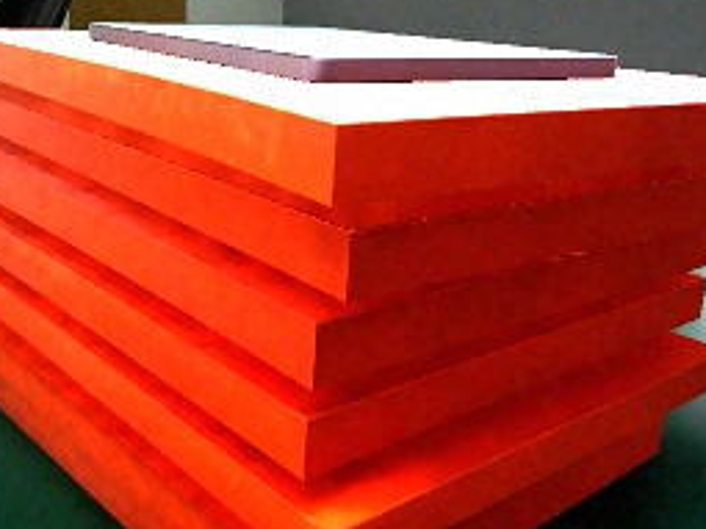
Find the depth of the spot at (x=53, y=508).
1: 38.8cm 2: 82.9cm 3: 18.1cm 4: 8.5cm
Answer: 1
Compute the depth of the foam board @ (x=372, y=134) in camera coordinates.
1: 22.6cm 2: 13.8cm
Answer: 1
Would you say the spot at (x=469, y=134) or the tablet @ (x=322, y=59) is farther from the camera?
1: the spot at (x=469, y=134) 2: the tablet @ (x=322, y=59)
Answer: 2
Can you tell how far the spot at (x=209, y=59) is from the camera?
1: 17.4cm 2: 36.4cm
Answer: 2
